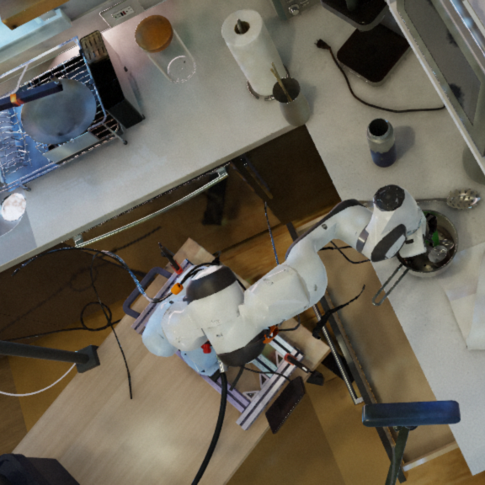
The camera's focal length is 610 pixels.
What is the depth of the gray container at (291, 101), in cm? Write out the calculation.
Actual size ≈ 8.0 cm
Edge pixels: (279, 107), (304, 96)
Apparent size = sqrt((304 - 279)^2 + (107 - 96)^2) = 27 px
Depth = focal length * actual size / apparent size = 610 * 8.0 / 27 = 180.7 cm
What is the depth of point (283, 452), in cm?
254.2
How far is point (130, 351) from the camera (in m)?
1.98
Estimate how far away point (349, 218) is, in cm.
142.5
